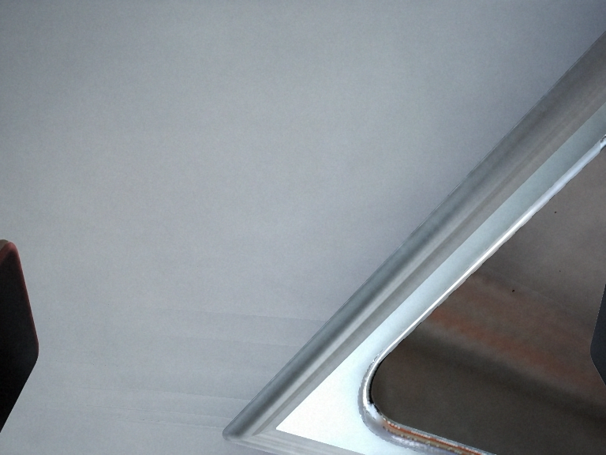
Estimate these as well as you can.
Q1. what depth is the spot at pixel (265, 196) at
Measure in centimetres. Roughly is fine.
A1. 24 cm

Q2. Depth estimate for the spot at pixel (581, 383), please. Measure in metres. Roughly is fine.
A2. 0.51 m

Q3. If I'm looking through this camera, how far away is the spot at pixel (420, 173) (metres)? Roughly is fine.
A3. 0.25 m

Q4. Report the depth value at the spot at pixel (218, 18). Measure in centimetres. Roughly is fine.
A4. 20 cm

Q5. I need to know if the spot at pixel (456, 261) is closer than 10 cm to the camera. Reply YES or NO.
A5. NO

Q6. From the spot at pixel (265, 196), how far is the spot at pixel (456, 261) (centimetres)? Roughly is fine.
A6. 8 cm

